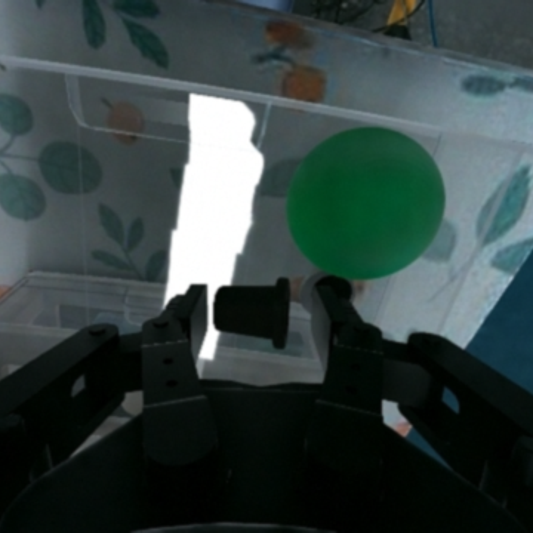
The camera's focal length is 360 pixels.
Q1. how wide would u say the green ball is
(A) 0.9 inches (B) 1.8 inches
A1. (B)

